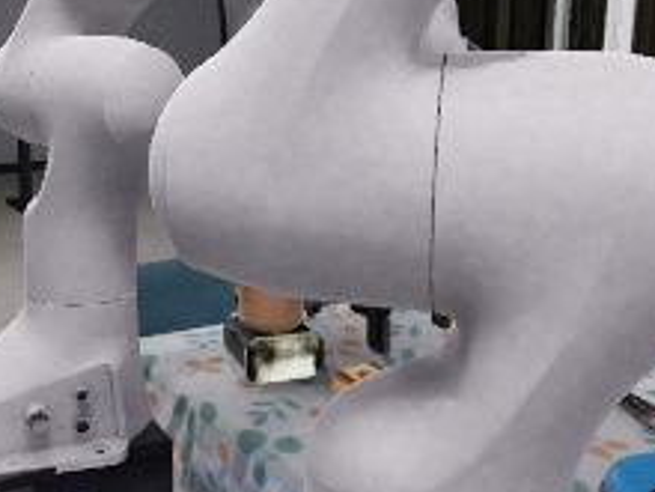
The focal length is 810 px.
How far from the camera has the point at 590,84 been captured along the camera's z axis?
0.301 m

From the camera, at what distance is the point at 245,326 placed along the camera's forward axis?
97.0 cm

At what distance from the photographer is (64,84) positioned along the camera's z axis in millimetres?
665

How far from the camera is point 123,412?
30.39 inches

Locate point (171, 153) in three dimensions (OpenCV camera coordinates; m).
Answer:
(-0.064, -0.038, 0.325)

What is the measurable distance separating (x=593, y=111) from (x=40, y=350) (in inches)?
23.27

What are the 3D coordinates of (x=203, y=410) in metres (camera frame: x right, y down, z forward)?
(-0.135, 0.173, 0.889)

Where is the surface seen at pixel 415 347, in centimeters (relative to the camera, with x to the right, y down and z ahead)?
(10.7, 12.5, 108.4)

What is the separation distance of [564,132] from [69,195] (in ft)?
1.697

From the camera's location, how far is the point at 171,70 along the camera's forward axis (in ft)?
2.221

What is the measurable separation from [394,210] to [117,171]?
44.9 centimetres

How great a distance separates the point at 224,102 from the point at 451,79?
0.088 metres

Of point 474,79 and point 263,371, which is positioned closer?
point 474,79

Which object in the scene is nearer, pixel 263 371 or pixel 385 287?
pixel 385 287

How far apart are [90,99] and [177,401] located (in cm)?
40.7

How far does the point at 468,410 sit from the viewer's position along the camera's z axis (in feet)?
1.059

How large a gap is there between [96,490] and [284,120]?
58.8 centimetres

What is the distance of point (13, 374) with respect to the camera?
73.1 centimetres

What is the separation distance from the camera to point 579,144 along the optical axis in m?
0.291

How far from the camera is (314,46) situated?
297 millimetres
